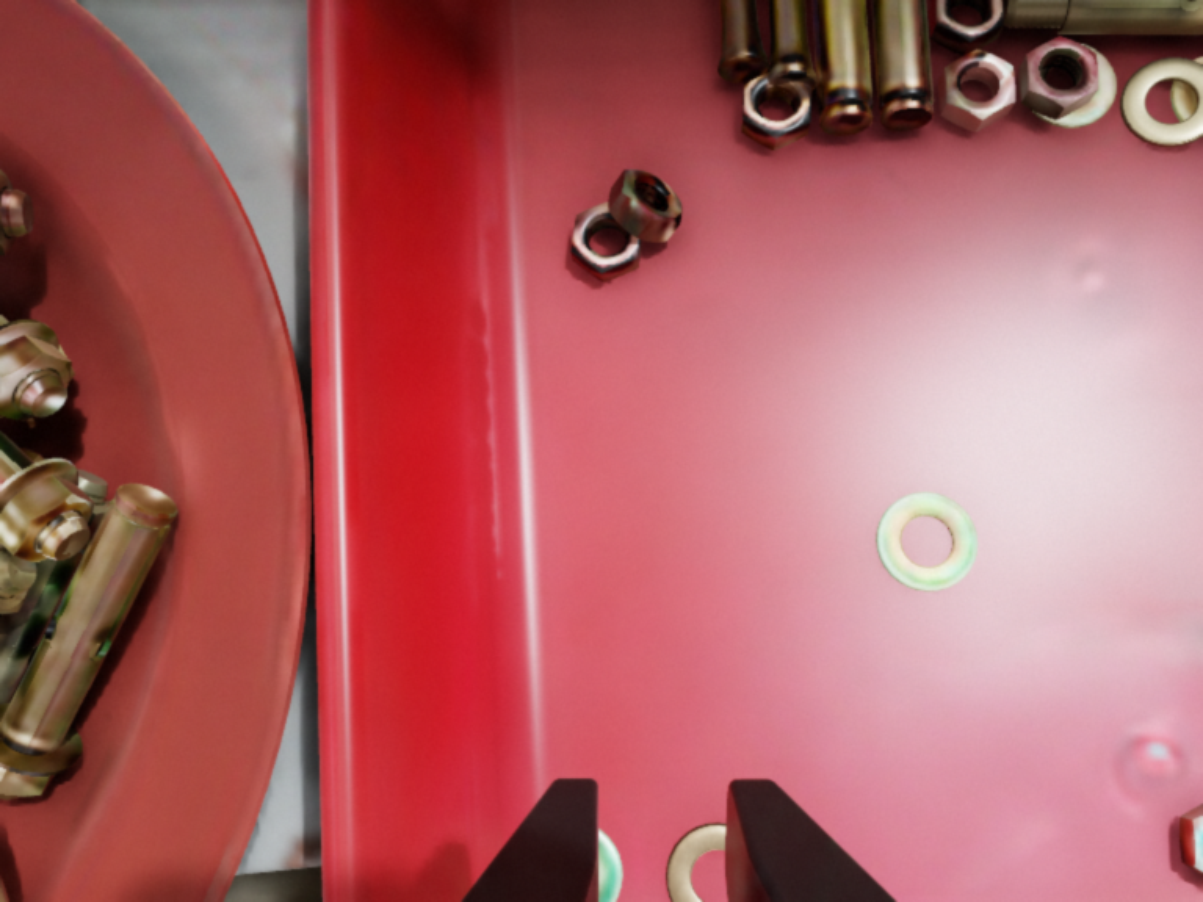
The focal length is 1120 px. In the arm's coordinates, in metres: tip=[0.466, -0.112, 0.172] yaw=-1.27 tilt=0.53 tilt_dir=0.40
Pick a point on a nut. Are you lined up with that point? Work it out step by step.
Nut: pixel (791, 130)
Where the gripper would land: (664, 768)
Offset right in the picture ≈ 0.023 m
Offset up in the picture ≈ 0.108 m
Picture right, in the arm's axes = (cos(yaw), sin(yaw)) = (cos(-1.27), sin(-1.27)) = (0.296, -0.955)
Picture up, in the arm's axes = (-sin(yaw), cos(yaw)) = (0.955, 0.296)
Move = offset right × picture right + offset up × picture up = 0.023 × (0.296, -0.955) + 0.108 × (0.955, 0.296) = (0.110, 0.010) m
Goal = tip + move = (0.466, -0.112) + (0.110, 0.010) = (0.576, -0.102) m
Length of the move = √(0.110² + 0.010²) = 0.110 m
Lined up (within 0.02 m)? 0.110 ≥ 0.02, so no
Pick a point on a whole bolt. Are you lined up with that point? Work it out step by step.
Whole bolt: pixel (68, 658)
Where the gripper would land: (664, 768)
Offset right in the picture ≈ -0.089 m
Offset up in the picture ≈ 0.017 m
Picture right, in the arm's axes = (cos(yaw), sin(yaw)) = (cos(-1.27), sin(-1.27)) = (0.296, -0.955)
Picture up, in the arm's axes = (-sin(yaw), cos(yaw)) = (0.955, 0.296)
Move = offset right × picture right + offset up × picture up = -0.089 × (0.296, -0.955) + 0.017 × (0.955, 0.296) = (-0.010, 0.090) m
Goal = tip + move = (0.466, -0.112) + (-0.010, 0.090) = (0.456, -0.022) m
Length of the move = √((-0.010)² + 0.090²) = 0.091 m
Lined up (within 0.02 m)? 0.091 ≥ 0.02, so no
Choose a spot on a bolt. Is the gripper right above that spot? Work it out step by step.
Bolt: pixel (851, 25)
Where the gripper would land: (664, 768)
Offset right in the picture ≈ 0.032 m
Offset up in the picture ≈ 0.125 m
Picture right, in the arm's axes = (cos(yaw), sin(yaw)) = (cos(-1.27), sin(-1.27)) = (0.296, -0.955)
Picture up, in the arm's axes = (-sin(yaw), cos(yaw)) = (0.955, 0.296)
Move = offset right × picture right + offset up × picture up = 0.032 × (0.296, -0.955) + 0.125 × (0.955, 0.296) = (0.129, 0.006) m
Goal = tip + move = (0.466, -0.112) + (0.129, 0.006) = (0.595, -0.106) m
Length of the move = √(0.129² + 0.006²) = 0.129 m
Lined up (within 0.02 m)? 0.129 ≥ 0.02, so no
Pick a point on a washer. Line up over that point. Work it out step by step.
Washer: pixel (685, 891)
Where the gripper would land: (664, 768)
Offset right in the picture ≈ 0.003 m
Offset up in the picture ≈ -0.018 m
Picture right, in the arm's axes = (cos(yaw), sin(yaw)) = (cos(-1.27), sin(-1.27)) = (0.296, -0.955)
Picture up, in the arm's axes = (-sin(yaw), cos(yaw)) = (0.955, 0.296)
Move = offset right × picture right + offset up × picture up = 0.003 × (0.296, -0.955) + (-0.018) × (0.955, 0.296) = (-0.016, -0.008) m
Goal = tip + move = (0.466, -0.112) + (-0.016, -0.008) = (0.450, -0.120) m
Length of the move = √((-0.016)² + (-0.008)²) = 0.018 m
Lined up already (within 0.02 m)? 0.018 < 0.02, so yes
